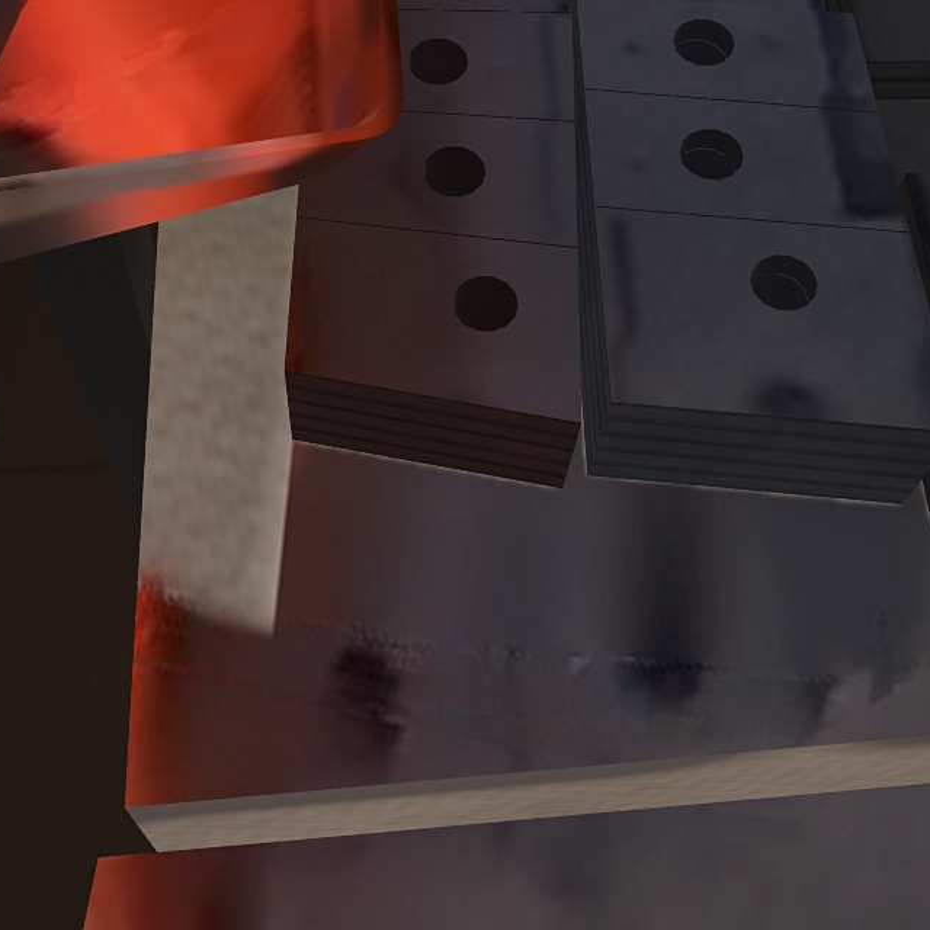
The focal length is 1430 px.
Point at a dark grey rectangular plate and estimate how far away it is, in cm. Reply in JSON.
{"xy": [611, 45], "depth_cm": 44.6}
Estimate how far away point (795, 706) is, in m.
0.403
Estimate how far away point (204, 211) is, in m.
0.481
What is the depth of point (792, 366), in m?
0.395
